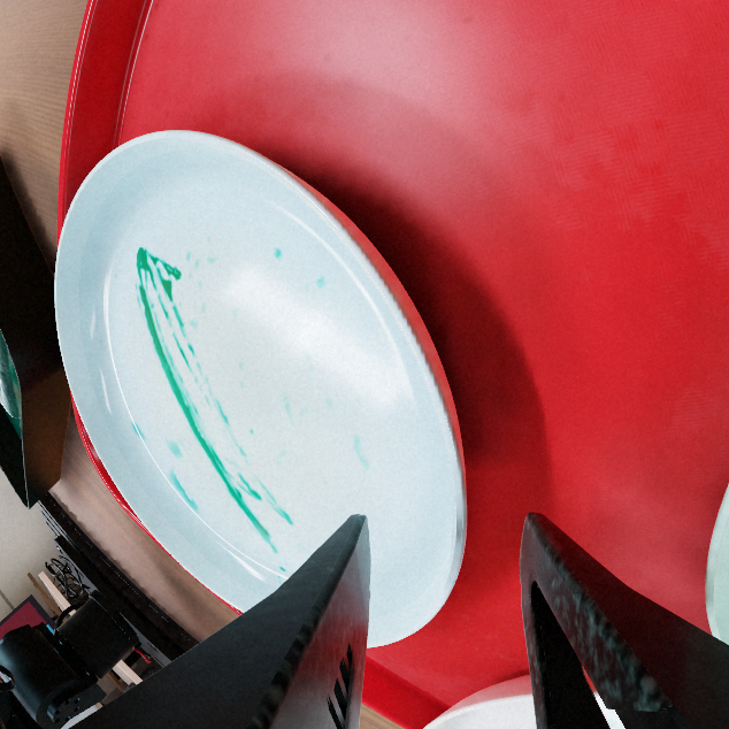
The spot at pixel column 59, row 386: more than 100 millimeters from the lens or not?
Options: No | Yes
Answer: Yes
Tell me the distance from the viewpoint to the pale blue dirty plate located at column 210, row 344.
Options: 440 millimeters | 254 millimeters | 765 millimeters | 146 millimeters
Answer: 146 millimeters
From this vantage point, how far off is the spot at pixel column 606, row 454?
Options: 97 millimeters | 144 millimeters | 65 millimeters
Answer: 97 millimeters
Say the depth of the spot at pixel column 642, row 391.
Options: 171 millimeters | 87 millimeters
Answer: 87 millimeters
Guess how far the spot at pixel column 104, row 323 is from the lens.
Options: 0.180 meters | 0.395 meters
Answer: 0.180 meters
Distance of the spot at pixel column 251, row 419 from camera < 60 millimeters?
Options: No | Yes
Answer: No
